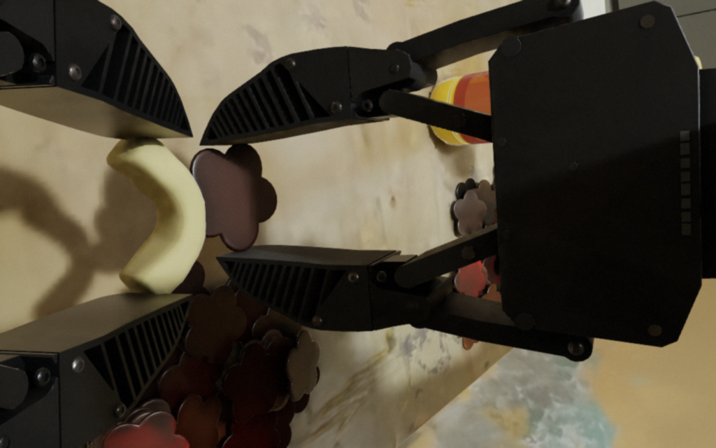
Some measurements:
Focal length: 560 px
1. Sideways, where's the flower-shaped disc at x=305, y=356 compared to the fingertips? Report lengths in cm. Digits only. Count right as positive.
+0.8
2. Along the tool's up/down axis, how far is the dark brown flower-shaped disc at x=215, y=320 from the gripper's pointing line? Report lengths in cm. Digits only. Positive means up.
-5.7
3. Homework: given the wrist camera view, must the robot's hand move up or down to point directly at the flower-shaped disc at x=305, y=356?
down
4. Report the depth value at the flower-shaped disc at x=305, y=356. Report lengths in cm. Digits only.
33.2
